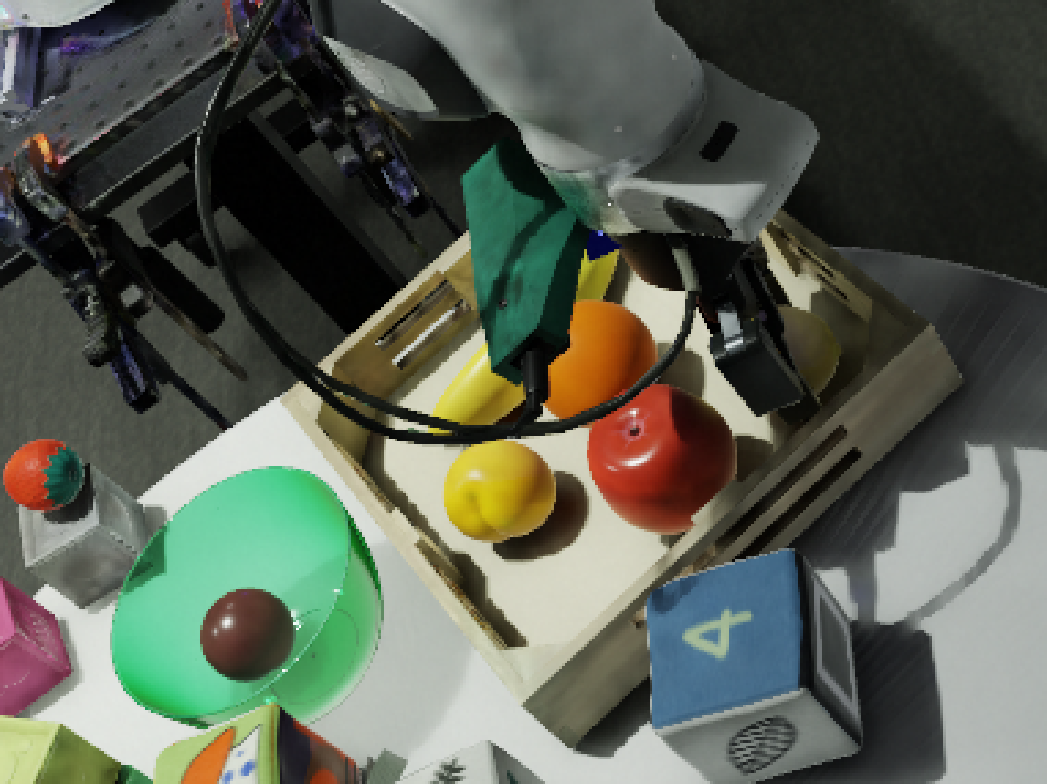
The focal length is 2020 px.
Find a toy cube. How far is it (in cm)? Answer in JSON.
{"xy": [724, 711], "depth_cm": 91.9}
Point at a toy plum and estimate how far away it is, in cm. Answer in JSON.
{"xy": [259, 634], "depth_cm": 112.1}
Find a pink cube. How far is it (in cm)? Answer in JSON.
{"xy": [9, 631], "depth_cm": 119.2}
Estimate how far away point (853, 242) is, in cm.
218.9
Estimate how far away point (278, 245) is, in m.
1.60
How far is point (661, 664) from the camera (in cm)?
94.7
